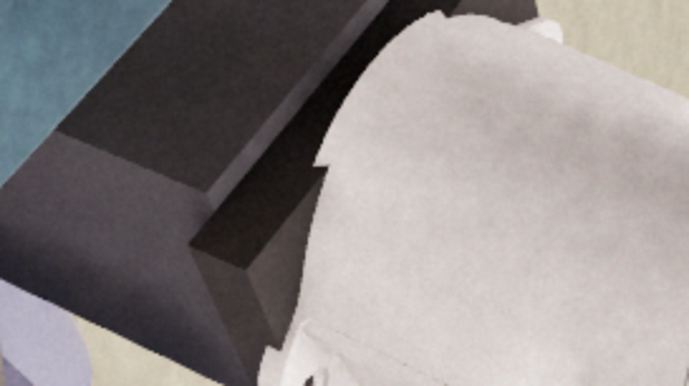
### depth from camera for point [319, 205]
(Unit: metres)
I'd say 0.637 metres.

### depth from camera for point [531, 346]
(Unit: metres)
I'd say 0.610 metres.

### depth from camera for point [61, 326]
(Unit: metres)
I'd say 1.144 metres.

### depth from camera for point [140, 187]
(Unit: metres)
I'd say 0.655 metres.

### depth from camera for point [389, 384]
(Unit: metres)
I'd say 0.662 metres.

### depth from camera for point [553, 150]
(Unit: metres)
I'd say 0.620 metres.

